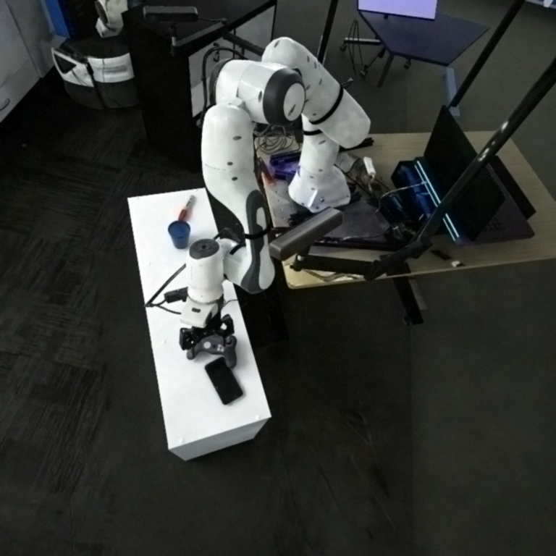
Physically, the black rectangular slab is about 13.7 centimeters in length.
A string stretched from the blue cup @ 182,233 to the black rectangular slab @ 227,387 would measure 57.6 centimeters.
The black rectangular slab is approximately 6.7 centimeters in width.
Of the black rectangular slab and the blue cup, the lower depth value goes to the black rectangular slab.
